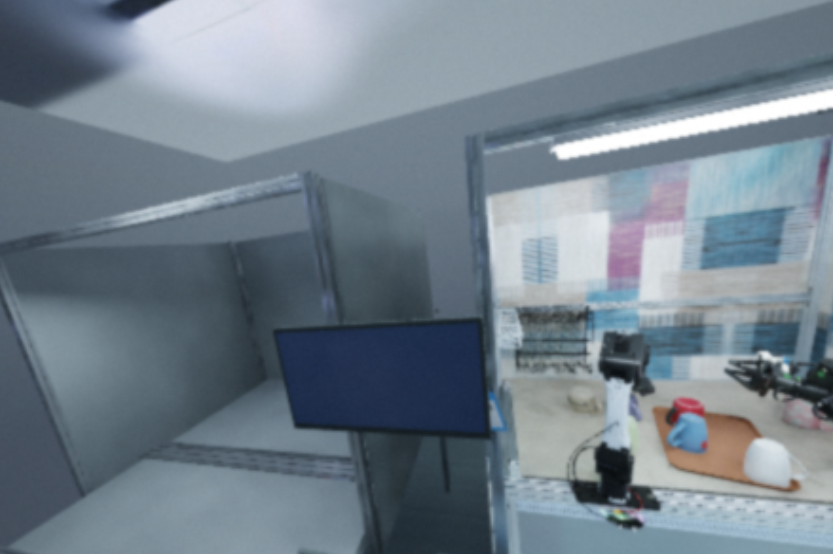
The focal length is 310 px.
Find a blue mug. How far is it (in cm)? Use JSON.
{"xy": [684, 439], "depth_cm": 100.1}
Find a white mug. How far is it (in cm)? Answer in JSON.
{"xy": [761, 460], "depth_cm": 84.3}
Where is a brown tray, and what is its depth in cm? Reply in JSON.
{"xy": [723, 441], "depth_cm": 102.6}
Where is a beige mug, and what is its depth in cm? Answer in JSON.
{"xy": [585, 403], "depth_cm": 125.6}
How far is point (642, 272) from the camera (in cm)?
139.7
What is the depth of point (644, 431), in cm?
112.6
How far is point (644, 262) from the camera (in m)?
1.385
